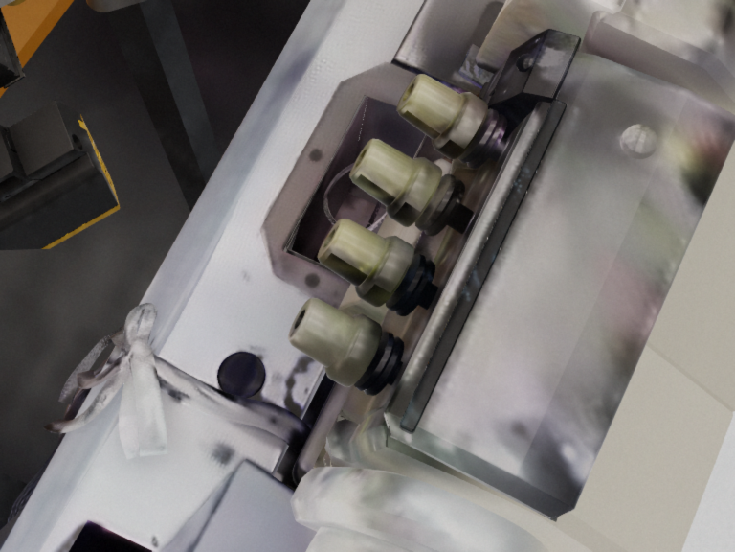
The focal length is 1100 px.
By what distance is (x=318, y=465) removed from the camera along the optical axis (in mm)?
543

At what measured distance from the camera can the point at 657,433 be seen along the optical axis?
16.28 inches

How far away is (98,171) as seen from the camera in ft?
1.239

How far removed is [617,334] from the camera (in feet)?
1.273

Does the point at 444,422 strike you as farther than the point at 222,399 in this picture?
No

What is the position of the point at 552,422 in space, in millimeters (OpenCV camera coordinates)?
(64, 50, 376)

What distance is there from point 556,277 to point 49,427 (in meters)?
0.358

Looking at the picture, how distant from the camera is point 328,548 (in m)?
0.449

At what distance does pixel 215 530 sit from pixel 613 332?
27.8cm

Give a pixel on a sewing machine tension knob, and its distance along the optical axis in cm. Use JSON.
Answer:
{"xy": [415, 181], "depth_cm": 41.8}

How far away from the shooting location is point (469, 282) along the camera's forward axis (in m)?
0.390

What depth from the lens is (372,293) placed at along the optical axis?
0.412m

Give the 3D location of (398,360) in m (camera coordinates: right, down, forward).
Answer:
(0.011, 0.031, 0.404)

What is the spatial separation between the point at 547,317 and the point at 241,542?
262 mm

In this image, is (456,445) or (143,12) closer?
(456,445)

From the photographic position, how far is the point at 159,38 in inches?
39.92

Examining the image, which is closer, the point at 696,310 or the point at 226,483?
the point at 696,310

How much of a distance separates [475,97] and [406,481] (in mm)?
153
